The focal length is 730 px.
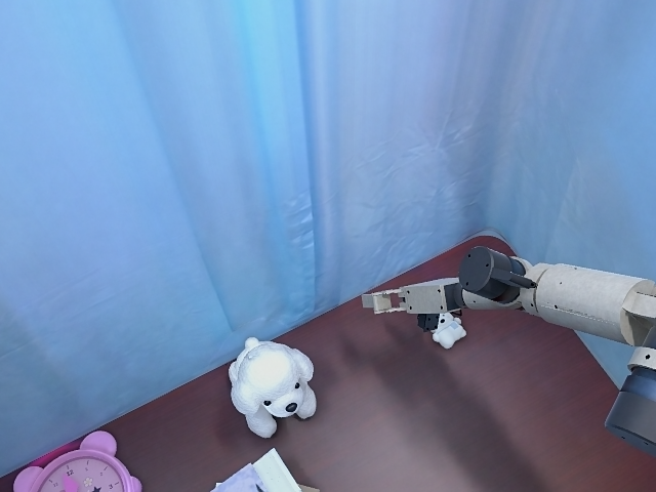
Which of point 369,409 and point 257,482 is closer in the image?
point 257,482

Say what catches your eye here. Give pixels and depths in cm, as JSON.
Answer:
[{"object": "white plush dog", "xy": [281, 371], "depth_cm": 107.9}]

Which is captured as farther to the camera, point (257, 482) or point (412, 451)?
point (412, 451)

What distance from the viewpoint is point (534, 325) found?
131.3 cm

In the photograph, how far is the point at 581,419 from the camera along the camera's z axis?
1224mm

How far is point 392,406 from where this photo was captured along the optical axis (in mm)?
1242

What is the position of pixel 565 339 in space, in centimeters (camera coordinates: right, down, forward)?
(42.2, 16.7, 129.7)

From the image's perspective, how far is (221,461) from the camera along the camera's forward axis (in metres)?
1.201

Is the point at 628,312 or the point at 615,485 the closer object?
the point at 628,312

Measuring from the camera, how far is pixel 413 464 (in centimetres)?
119.2

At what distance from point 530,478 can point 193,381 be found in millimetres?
587

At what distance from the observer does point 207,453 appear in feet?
3.965

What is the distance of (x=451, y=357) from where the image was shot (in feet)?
4.217

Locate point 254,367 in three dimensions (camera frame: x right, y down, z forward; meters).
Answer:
(-0.108, 0.180, 1.079)

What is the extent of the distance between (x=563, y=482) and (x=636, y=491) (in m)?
0.114

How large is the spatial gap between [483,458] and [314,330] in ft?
1.190

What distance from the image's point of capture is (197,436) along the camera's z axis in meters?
1.224

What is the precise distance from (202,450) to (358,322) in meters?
0.350
